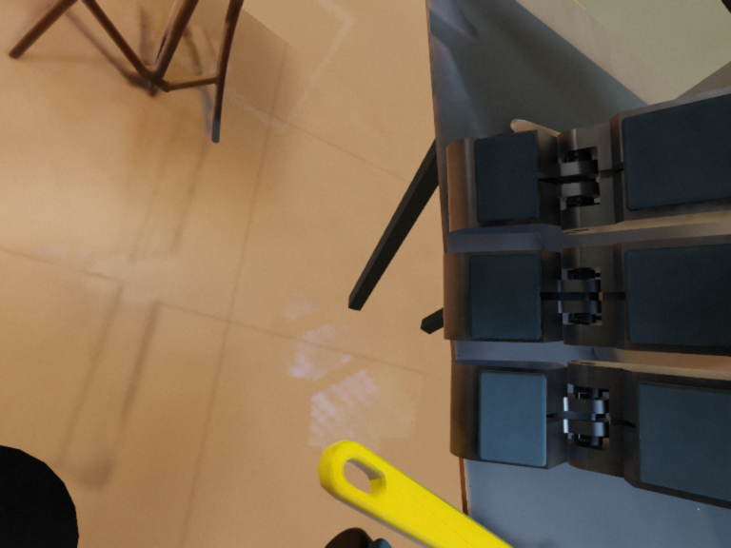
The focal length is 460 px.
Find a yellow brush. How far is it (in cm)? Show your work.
Pixel: (403, 506)
Opposite edges: (396, 532), (426, 487)
Size in the image = √((426 − 396)² + (532 − 487)²) = 54 px
Actual size ≈ 1.4 cm
Distance from the camera = focal length × actual size / size in the image = 460 × 1.4 / 54 = 11.9 cm
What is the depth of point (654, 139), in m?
0.104
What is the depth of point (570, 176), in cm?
12.4
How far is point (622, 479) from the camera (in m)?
0.197
